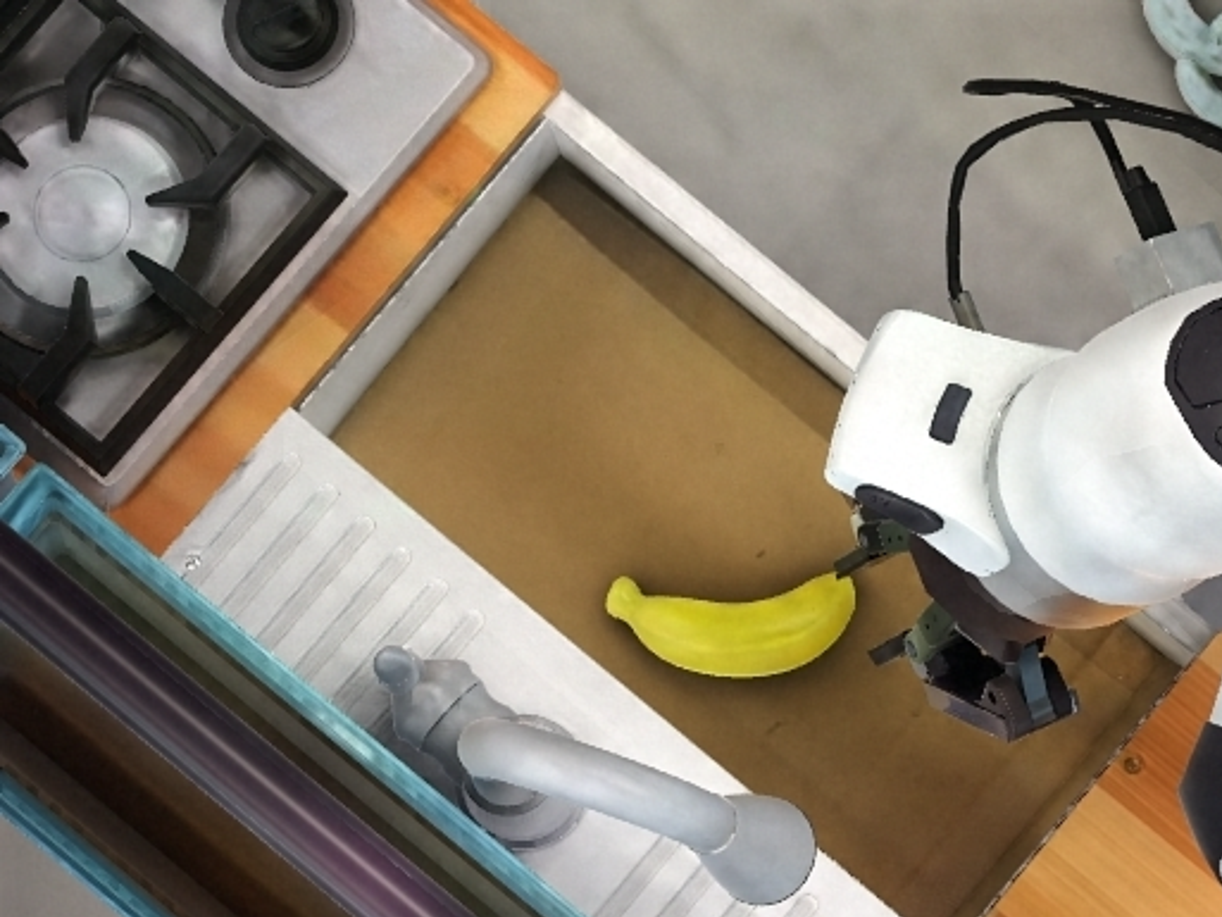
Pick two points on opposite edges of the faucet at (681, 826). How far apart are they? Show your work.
Physical span ≈ 13.0 cm
Opposite edges: (462, 763), (814, 865)
Apparent span = √((814 - 462)² + (865 - 763)²) = 366 px
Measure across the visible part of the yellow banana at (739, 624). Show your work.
Physical span ≈ 8.5 cm
Opposite edges: (631, 627), (847, 622)
Apparent span = √((847 - 631)² + (627 - 622)²) = 216 px
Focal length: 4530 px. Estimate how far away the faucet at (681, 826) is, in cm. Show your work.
Depth = focal length · physical span / apparent span = 4530 · 13.0 / 366 = 160.9 cm
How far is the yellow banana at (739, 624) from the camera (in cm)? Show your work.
Depth = focal length · physical span / apparent span = 4530 · 8.5 / 216 = 178.3 cm
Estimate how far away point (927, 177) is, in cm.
229.5
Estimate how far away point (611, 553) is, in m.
1.79
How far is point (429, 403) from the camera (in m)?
1.80
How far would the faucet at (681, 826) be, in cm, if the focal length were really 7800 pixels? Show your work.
Depth = focal length · physical span / apparent span = 7800 · 13.0 / 366 = 277.0 cm
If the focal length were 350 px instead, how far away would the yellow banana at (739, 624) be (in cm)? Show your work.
Depth = focal length · physical span / apparent span = 350 · 8.5 / 216 = 13.8 cm
